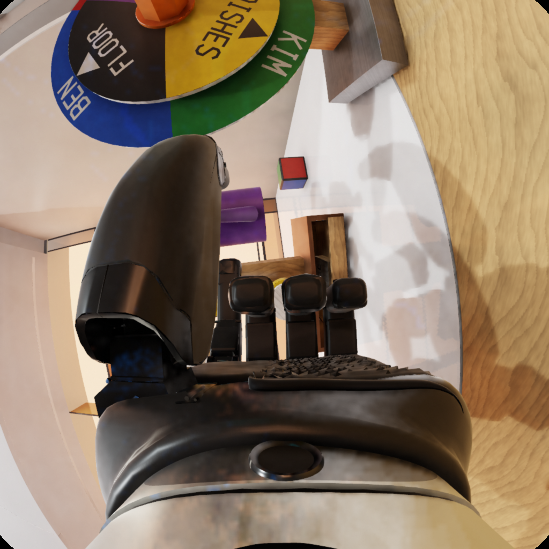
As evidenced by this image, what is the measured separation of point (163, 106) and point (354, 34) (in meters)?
0.116

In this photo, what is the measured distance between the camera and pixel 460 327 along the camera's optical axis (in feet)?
0.318

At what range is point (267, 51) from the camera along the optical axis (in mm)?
102

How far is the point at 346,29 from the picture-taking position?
103mm

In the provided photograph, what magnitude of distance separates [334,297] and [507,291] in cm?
7.1

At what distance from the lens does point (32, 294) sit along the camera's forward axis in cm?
56.1

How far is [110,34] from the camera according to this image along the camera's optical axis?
0.075 m

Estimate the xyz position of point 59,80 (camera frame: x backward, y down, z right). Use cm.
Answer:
(-8.7, -11.7, -12.9)

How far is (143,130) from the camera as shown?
10.9cm

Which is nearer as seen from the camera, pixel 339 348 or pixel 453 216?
pixel 453 216

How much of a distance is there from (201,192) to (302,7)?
139 millimetres

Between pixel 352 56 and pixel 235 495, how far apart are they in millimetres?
183

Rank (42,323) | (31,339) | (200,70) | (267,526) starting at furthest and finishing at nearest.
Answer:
1. (42,323)
2. (31,339)
3. (200,70)
4. (267,526)

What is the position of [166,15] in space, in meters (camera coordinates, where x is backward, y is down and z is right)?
(-0.074, -0.127, -0.053)

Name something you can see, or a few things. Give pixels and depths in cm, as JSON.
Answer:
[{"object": "cube", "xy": [293, 173], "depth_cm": 33.1}]

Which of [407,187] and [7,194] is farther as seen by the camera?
[7,194]

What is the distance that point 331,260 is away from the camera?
229mm

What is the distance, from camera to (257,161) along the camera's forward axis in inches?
19.63
